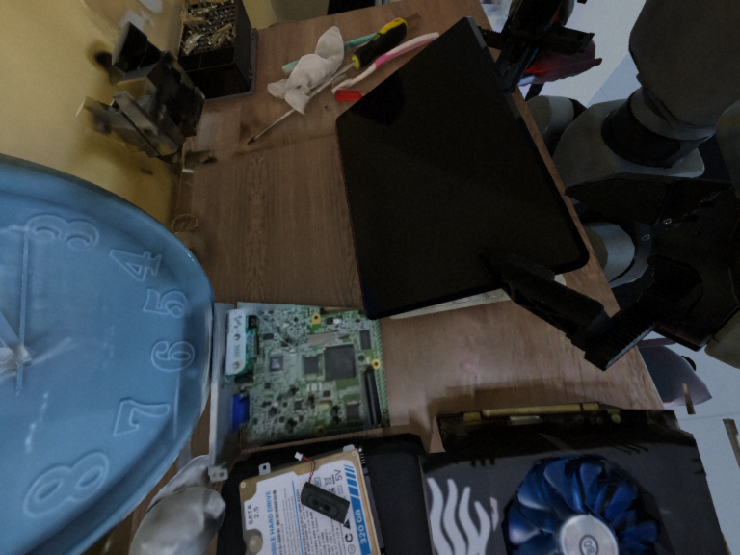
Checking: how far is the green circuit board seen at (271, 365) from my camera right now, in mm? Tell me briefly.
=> 236 mm.
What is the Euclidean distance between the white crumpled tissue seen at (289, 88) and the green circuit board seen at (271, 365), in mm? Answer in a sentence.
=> It's about 377 mm.
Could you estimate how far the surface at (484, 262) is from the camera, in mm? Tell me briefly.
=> Around 169 mm.
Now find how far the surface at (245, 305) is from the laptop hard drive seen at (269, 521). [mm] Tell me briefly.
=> Roughly 182 mm in a straight line.
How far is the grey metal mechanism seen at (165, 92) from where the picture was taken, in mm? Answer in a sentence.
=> It's 262 mm away.
